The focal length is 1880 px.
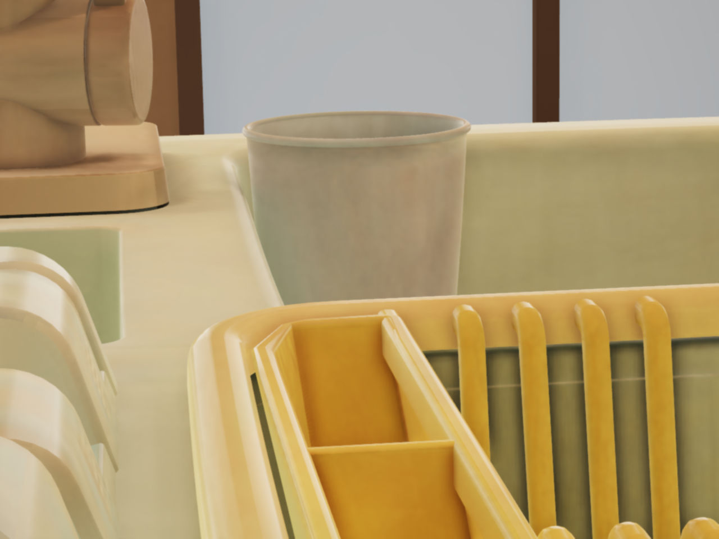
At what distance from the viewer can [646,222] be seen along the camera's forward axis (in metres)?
0.476

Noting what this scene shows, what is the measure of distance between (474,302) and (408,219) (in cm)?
14.0

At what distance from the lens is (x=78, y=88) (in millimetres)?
367

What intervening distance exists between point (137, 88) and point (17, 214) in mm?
35

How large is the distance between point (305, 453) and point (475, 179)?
0.289 metres

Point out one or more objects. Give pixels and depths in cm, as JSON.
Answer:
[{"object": "yellow dish rack", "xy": [361, 469], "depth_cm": 18.8}]

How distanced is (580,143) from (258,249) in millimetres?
162

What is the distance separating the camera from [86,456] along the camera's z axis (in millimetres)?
180

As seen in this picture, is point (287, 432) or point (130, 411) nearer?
point (287, 432)

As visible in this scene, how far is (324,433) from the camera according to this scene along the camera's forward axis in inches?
9.61

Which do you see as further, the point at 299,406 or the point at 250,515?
the point at 299,406

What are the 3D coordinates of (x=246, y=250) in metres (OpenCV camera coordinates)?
(-0.020, -0.003, 0.326)

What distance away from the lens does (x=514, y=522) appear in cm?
16.5

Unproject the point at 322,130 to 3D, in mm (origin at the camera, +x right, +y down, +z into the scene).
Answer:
(-8, -32, 429)

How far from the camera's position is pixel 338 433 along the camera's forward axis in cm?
24.4

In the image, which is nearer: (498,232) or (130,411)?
(130,411)

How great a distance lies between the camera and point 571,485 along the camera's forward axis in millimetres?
256

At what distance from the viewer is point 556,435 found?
255 mm
